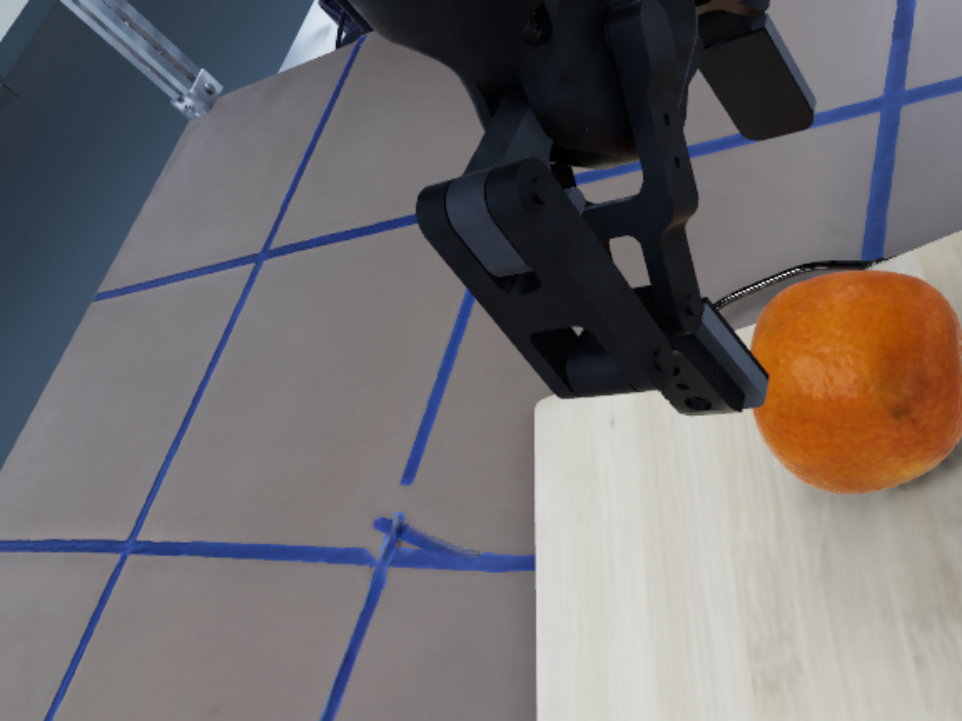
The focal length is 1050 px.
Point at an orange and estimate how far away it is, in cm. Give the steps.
Position in the image: (874, 378)
Endpoints: (858, 270), (864, 493)
Span in the image = √((864 - 858)² + (493 - 270)²) = 223 px
True span ≈ 7.6 cm
Depth = focal length · true span / span in the image = 1050 · 7.6 / 223 = 35.8 cm
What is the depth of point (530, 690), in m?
0.444
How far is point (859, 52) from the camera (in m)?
0.534
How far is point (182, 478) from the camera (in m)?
0.699
